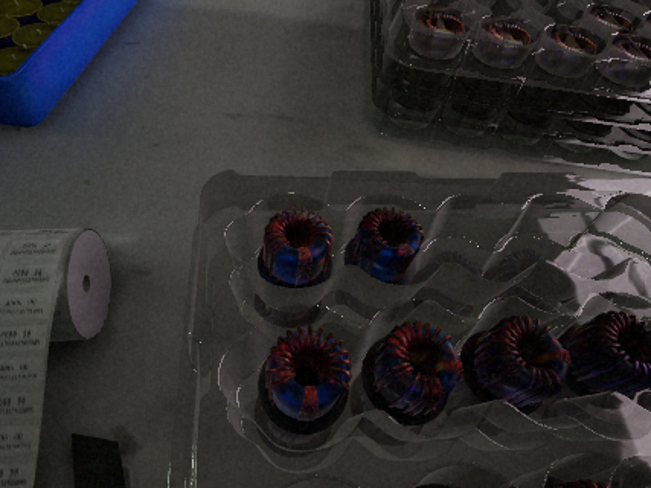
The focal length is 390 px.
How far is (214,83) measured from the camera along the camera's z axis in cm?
31.6

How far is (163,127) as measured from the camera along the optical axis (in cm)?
27.7

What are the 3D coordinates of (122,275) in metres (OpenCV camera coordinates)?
(-0.110, 0.017, 0.206)

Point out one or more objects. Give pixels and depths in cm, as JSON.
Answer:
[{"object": "coil", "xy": [413, 359], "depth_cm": 16.0}]

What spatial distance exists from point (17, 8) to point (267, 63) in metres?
0.199

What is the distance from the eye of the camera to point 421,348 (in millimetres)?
154

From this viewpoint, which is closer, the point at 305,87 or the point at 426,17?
the point at 426,17

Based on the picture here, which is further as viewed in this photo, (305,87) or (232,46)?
(232,46)

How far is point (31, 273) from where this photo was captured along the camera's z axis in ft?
0.478

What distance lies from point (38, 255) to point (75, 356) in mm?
57

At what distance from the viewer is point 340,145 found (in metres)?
0.291

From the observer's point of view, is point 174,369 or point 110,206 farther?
point 110,206

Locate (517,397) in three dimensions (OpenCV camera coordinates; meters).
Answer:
(0.072, 0.057, 0.152)

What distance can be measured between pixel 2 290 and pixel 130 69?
9.41 inches

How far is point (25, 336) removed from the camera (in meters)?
0.139

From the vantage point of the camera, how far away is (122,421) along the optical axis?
0.167 m

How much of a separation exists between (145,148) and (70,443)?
182mm

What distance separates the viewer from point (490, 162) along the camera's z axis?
0.989ft
